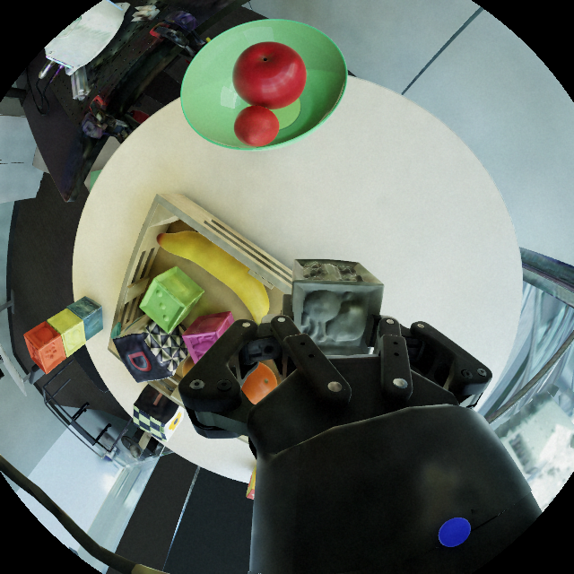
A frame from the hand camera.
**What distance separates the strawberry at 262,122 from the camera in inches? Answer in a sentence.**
The strawberry at 262,122 has a depth from the camera of 7.1 inches.

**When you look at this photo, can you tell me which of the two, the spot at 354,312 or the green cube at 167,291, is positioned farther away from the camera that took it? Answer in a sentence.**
Out of the spot at 354,312 and the green cube at 167,291, the one further from the camera is the green cube at 167,291.

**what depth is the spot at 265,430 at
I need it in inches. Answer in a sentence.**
In camera coordinates, the spot at 265,430 has a depth of 2.5 inches.

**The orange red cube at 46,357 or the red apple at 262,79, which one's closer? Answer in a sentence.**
Of the red apple at 262,79 and the orange red cube at 46,357, the camera is closer to the red apple.

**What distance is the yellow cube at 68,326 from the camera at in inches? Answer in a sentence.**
Measured from the camera, the yellow cube at 68,326 is 10.6 inches away.

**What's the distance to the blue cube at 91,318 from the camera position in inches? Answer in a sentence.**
The range from the camera to the blue cube at 91,318 is 12.8 inches.

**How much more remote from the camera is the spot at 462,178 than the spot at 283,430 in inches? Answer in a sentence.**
Seen from the camera, the spot at 462,178 lies further off than the spot at 283,430 by about 6.2 inches.

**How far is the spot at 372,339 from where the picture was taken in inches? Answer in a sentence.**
From the lens, the spot at 372,339 is about 5.5 inches away.

